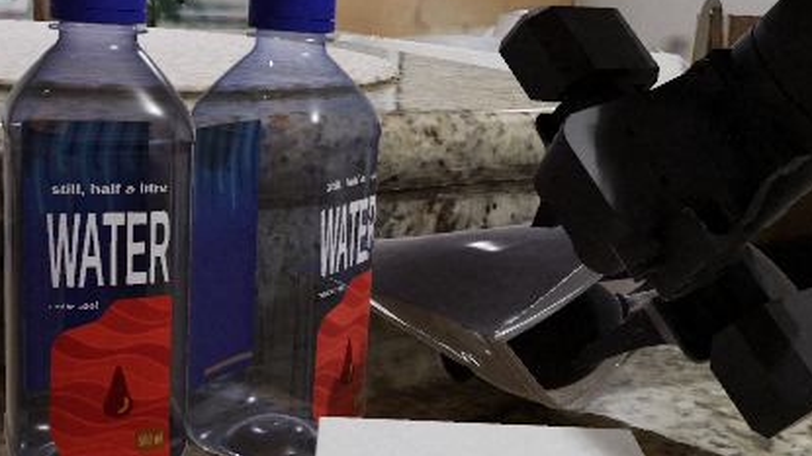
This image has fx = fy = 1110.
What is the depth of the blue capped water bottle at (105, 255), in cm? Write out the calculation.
True size ≈ 6.0 cm
Edge pixels: (4, 257), (189, 254)
Size in the image = √((189 - 4)² + (257 - 254)²) = 185 px
Depth = focal length · true size / size in the image = 1110 · 6.0 / 185 = 36.0 cm
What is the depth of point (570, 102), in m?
0.44
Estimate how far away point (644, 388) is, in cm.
51.9
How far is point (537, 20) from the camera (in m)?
0.43
